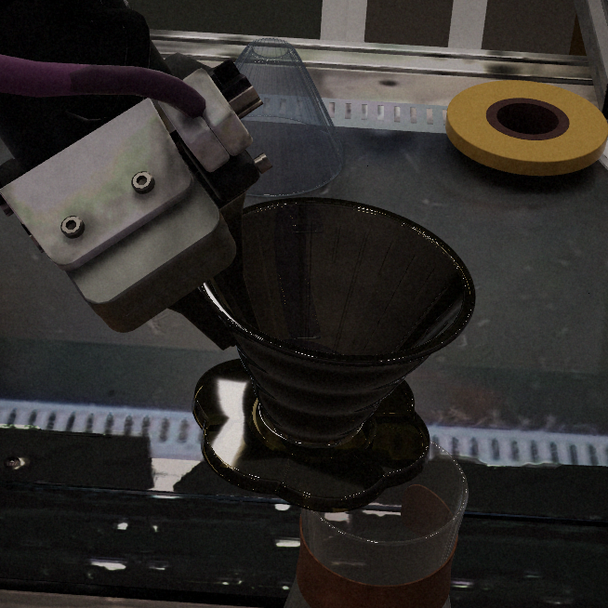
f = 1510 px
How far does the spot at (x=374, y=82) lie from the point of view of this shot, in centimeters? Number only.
119.3

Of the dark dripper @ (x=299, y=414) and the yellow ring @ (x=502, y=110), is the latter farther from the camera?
yes

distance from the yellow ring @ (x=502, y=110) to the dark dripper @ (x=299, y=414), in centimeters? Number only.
59.0

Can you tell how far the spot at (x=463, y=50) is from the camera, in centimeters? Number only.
125.2

